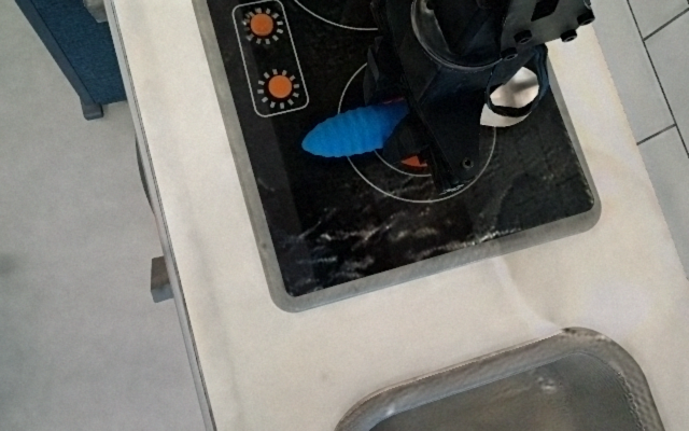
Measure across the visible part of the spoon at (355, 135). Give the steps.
True size ≈ 2.3 cm
Edges: (350, 110), (360, 154)
Apparent size = √((360 − 350)² + (154 − 110)²) = 45 px
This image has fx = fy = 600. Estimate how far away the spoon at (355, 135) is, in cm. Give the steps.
Distance = focal length × true size / apparent size = 600 × 2.3 / 45 = 30.7 cm
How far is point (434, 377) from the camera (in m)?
0.31
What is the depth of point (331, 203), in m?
0.32
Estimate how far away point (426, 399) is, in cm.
31.1
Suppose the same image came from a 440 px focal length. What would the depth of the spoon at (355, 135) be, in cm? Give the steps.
Distance = focal length × true size / apparent size = 440 × 2.3 / 45 = 22.5 cm
